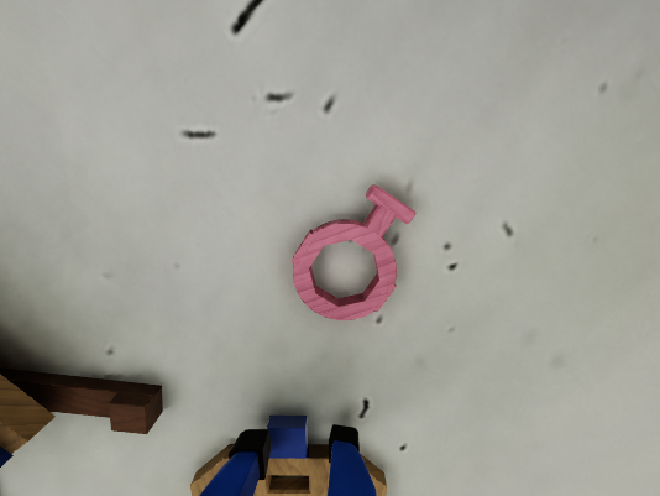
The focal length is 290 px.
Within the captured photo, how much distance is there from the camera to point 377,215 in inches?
3.78

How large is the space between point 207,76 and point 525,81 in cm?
9.8

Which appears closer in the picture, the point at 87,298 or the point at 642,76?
the point at 642,76

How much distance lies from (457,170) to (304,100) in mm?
55

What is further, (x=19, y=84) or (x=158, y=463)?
(x=158, y=463)

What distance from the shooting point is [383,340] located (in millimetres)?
117

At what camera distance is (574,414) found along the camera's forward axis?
126 mm

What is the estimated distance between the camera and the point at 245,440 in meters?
0.11

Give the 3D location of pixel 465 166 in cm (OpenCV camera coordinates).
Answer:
(4.5, -2.7, 9.9)

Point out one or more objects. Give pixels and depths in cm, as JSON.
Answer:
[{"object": "ring", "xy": [339, 229], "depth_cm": 9.7}]

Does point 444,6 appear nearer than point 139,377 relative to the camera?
Yes

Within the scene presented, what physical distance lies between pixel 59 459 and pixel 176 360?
0.08m

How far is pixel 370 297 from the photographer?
0.10 metres

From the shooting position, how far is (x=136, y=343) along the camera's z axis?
11.8 cm

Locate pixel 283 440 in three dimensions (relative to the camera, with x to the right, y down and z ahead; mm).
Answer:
(-19, 81, 121)

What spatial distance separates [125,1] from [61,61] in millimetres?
27

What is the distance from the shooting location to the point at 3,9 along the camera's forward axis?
0.09 m

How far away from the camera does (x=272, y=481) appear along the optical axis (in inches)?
5.23
